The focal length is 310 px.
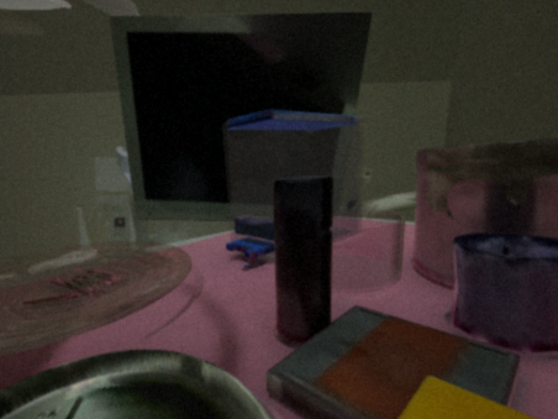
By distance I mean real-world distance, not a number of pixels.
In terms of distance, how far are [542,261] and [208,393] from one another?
0.09m

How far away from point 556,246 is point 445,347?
0.168 ft

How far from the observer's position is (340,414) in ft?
0.21

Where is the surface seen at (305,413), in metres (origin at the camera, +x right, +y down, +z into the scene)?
(0.005, 0.047, 0.069)

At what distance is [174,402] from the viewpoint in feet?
0.23

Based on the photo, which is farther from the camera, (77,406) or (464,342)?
(464,342)

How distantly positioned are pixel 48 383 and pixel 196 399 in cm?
4.0

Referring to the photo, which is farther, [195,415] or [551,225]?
[551,225]

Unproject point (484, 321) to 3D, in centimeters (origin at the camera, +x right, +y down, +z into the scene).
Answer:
(5.9, 3.4, 10.0)

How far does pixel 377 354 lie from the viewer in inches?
3.29

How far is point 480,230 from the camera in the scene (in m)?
0.13

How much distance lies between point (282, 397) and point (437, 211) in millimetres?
106

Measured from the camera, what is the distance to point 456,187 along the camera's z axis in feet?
0.45

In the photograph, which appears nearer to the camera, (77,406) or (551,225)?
(77,406)

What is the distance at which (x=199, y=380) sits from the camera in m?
0.07

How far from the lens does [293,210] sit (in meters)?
0.09

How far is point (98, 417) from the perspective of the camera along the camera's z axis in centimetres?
6.4
